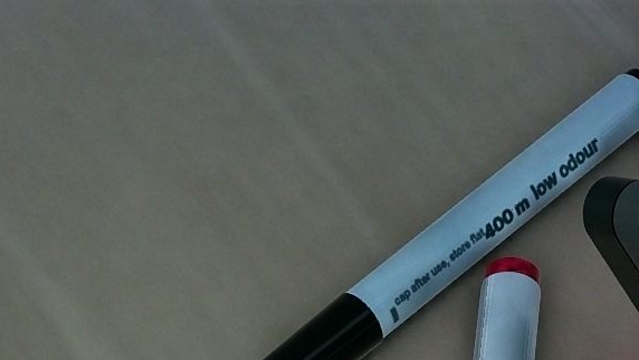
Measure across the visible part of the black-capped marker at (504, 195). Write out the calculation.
True size ≈ 1.6 cm
Edge pixels: (490, 177), (525, 222)
Apparent size = √((525 - 490)² + (222 - 177)²) = 57 px
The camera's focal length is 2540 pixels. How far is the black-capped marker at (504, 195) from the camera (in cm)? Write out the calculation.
Distance = focal length × true size / apparent size = 2540 × 1.6 / 57 = 71.3 cm
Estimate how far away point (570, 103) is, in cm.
72.6
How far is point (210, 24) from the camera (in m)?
0.74
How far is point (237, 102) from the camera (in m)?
0.73
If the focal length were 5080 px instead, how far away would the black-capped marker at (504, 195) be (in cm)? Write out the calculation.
Distance = focal length × true size / apparent size = 5080 × 1.6 / 57 = 142.6 cm
